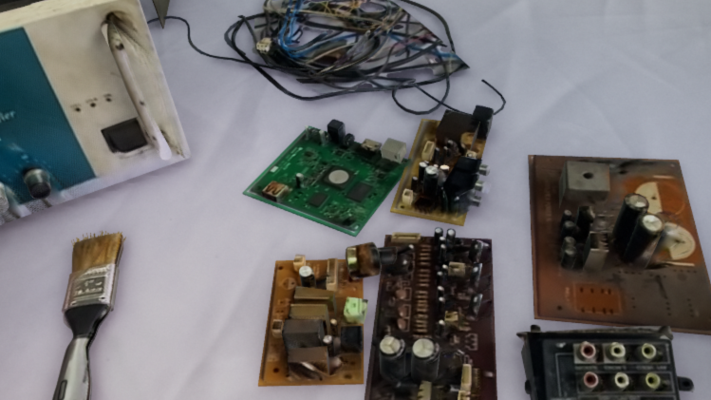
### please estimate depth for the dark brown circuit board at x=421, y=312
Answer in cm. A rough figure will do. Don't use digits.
thirty-nine centimetres

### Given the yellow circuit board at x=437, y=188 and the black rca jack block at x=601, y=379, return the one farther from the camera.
the yellow circuit board

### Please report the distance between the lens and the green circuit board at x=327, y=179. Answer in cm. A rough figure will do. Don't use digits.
forty-eight centimetres

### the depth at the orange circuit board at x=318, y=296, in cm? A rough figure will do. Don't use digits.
thirty-eight centimetres

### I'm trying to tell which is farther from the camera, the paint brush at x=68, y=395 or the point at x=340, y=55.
the point at x=340, y=55

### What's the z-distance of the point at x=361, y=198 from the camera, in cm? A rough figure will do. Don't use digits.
forty-six centimetres

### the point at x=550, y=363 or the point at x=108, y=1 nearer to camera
the point at x=550, y=363

